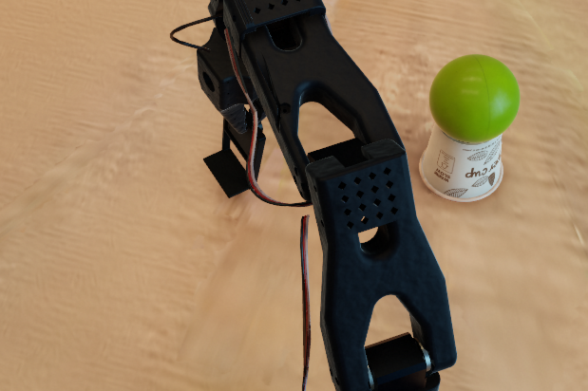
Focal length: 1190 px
### Judging by the image, how wide do you think the green ball is? (Unit: millimetres)
61 millimetres

### Depth reading at the green ball? (Unit: millimetres)
808 millimetres

